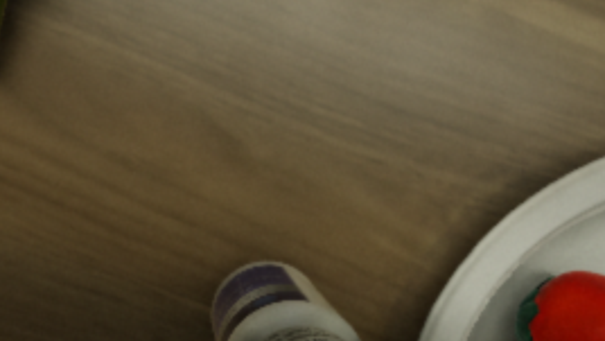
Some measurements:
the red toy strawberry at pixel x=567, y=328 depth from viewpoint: 21.6 centimetres.
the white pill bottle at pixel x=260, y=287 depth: 19.1 centimetres.
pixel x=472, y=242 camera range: 24.7 centimetres.
